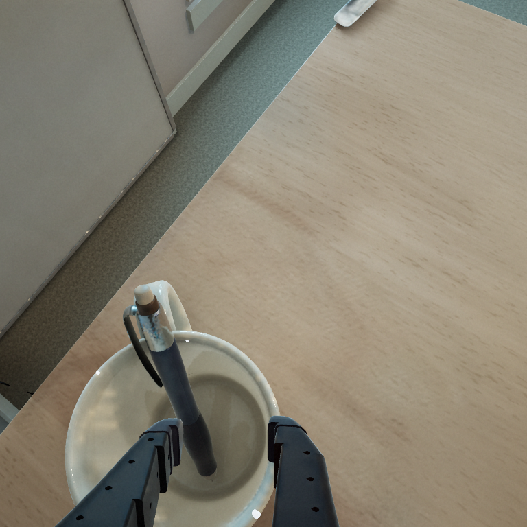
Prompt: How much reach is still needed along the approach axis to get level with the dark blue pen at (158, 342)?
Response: 19 millimetres

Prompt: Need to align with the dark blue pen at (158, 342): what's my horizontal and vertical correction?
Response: 24 millimetres to the left, 22 millimetres up

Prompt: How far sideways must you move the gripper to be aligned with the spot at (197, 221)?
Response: 24 millimetres to the left

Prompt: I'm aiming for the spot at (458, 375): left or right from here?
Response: right

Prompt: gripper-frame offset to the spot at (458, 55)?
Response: 176 millimetres to the right, 163 millimetres up, 239 millimetres forward

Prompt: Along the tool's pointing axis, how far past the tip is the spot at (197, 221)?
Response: 172 millimetres

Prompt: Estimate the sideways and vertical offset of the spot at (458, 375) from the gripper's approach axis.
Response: 132 millimetres to the right, 37 millimetres down

